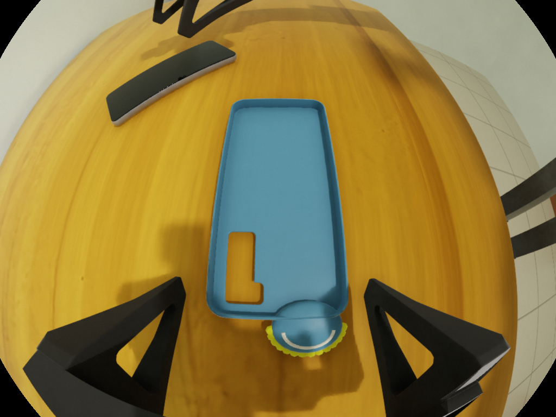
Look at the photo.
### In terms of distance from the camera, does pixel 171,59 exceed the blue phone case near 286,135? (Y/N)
Y

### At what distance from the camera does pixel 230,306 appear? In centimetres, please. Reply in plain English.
The camera is separated from pixel 230,306 by 11.5 centimetres.

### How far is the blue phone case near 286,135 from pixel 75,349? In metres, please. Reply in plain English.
The vector from the blue phone case near 286,135 to pixel 75,349 has a length of 0.174 metres.

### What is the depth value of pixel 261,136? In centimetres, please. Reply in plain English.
The distance from the camera to pixel 261,136 is 16.3 centimetres.

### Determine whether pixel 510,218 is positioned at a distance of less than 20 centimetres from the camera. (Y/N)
N

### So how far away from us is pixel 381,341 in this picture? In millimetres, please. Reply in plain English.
The z-distance from the camera to pixel 381,341 is 82 millimetres.

